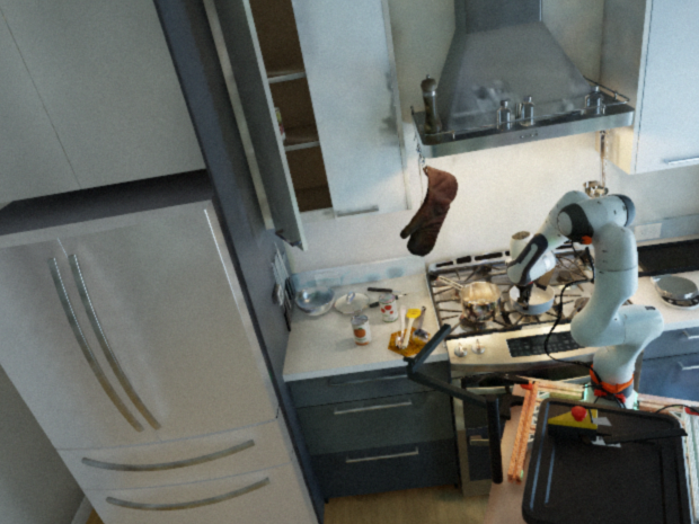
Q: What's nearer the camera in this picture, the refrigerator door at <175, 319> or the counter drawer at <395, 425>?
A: The refrigerator door
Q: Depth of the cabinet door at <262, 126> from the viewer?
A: 1.84 m
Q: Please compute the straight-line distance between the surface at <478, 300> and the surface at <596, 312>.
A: 0.81 m
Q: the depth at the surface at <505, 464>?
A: 1.62 m
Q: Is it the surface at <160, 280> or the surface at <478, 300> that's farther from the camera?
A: The surface at <478, 300>
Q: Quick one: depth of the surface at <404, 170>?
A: 2.06 m
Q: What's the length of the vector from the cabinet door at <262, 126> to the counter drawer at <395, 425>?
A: 1.40 m
